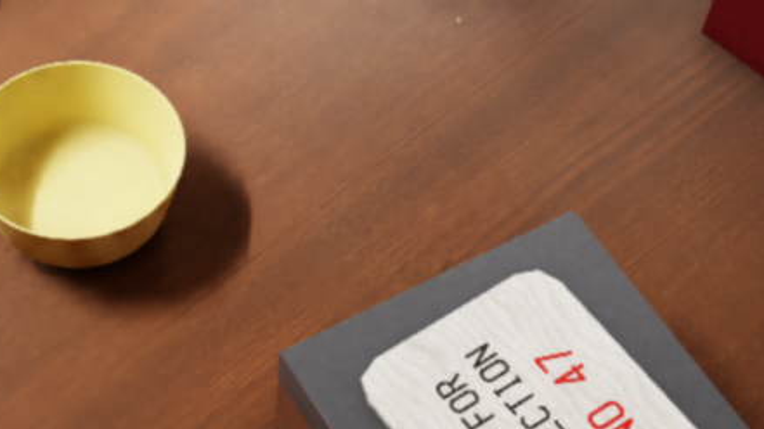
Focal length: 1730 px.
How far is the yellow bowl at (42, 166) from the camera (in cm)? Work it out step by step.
Real size ≈ 12.0 cm
Edges: (22, 73), (138, 247)
Apparent size = √((138 - 22)² + (247 - 73)²) = 209 px
Distance from the camera = focal length · real size / apparent size = 1730 · 12.0 / 209 = 99.3 cm
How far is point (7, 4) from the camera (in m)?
1.037
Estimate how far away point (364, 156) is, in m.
0.985
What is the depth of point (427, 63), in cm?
101.8
